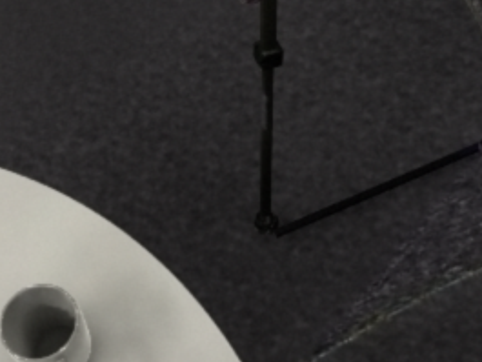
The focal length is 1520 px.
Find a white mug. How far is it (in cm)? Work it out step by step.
Pixel: (44, 344)
Edge pixels: (6, 303), (88, 358)
Size in pixels = sqrt((88 - 6)^2 + (358 - 303)^2) = 99 px
True size: about 10.8 cm
Distance = focal length * true size / size in pixels = 1520 * 10.8 / 99 = 165.8 cm
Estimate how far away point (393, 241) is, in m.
2.483
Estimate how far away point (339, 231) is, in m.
2.507
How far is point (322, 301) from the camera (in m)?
2.458
